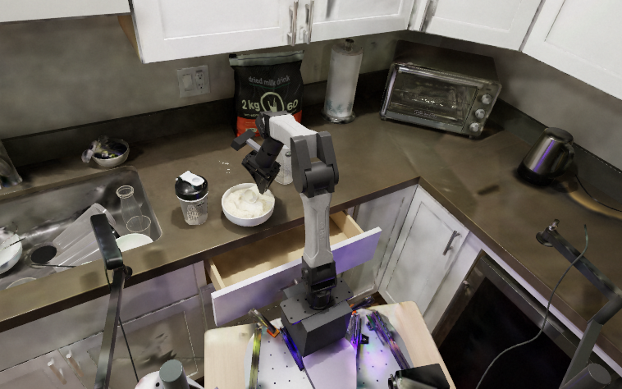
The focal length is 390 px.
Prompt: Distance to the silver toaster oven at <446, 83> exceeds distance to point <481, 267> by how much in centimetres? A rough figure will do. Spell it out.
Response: Twenty-one centimetres.

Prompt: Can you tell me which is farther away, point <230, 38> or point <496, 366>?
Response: Point <496, 366>.

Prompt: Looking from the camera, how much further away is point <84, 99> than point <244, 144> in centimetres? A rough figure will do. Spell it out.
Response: Eighteen centimetres.

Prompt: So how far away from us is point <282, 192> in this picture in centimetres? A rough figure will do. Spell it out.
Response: One hundred thirty-eight centimetres.

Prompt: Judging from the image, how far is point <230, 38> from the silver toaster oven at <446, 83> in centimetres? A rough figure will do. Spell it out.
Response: Ninety-two centimetres.

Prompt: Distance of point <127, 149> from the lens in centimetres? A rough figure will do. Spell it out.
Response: One hundred thirty-nine centimetres.

